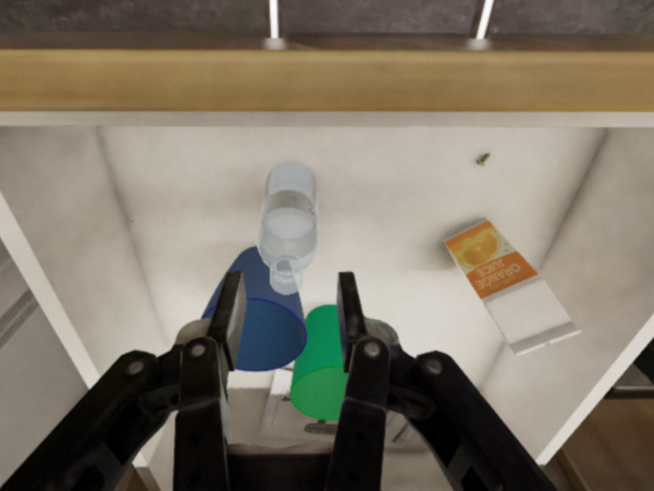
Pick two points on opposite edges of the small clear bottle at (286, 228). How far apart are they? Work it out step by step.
Real span: about 3.3 cm
Endpoints: (258, 228), (318, 228)
Span in pixels = 318 - 258 = 60 px
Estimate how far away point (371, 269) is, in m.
0.31
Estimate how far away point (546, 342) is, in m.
0.20
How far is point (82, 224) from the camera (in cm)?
22.1
